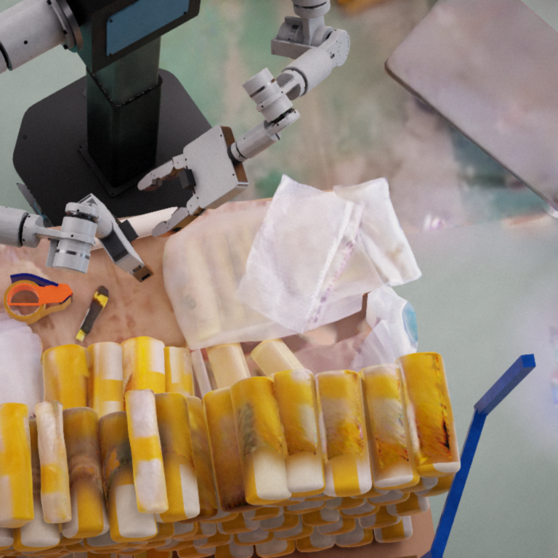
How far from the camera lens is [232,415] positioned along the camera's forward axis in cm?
324.1

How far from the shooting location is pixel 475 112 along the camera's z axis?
14.985 ft

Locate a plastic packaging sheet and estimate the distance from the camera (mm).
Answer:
(305,219), 3692 mm

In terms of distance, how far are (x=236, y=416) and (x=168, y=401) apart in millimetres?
142

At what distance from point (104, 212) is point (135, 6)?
0.480 metres

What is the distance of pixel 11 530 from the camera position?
3.071 metres

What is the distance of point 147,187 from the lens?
11.991ft

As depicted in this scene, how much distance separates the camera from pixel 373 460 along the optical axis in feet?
10.525

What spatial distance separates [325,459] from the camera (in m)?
3.179

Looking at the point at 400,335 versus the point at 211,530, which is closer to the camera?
the point at 211,530

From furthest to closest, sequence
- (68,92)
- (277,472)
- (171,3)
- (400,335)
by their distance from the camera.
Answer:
1. (68,92)
2. (400,335)
3. (171,3)
4. (277,472)

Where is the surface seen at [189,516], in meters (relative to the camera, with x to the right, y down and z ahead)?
(-0.177, 0.467, 3.118)

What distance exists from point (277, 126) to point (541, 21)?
159.1 cm

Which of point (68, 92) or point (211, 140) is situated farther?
point (68, 92)

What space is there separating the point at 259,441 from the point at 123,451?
0.890 ft

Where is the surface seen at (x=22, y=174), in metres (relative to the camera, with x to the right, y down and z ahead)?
(-0.690, -0.281, 4.263)

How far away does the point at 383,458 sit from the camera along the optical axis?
319.2cm

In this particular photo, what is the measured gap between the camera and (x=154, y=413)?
10.232 feet
